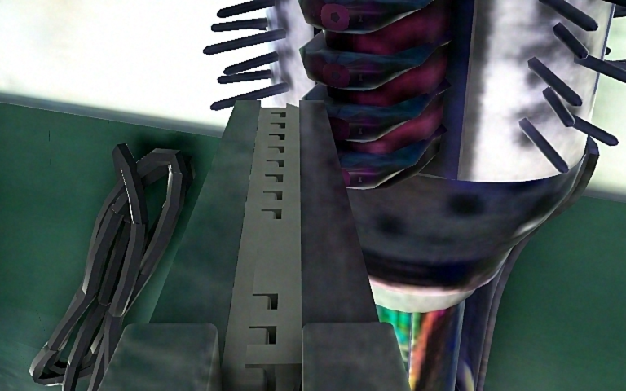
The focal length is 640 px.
the surface at (412, 348) range from camera: 15.8 cm
viewer distance to the surface at (204, 177): 22.6 cm
camera proximity the surface at (149, 2) vs the surface at (279, 169): the surface at (279, 169)
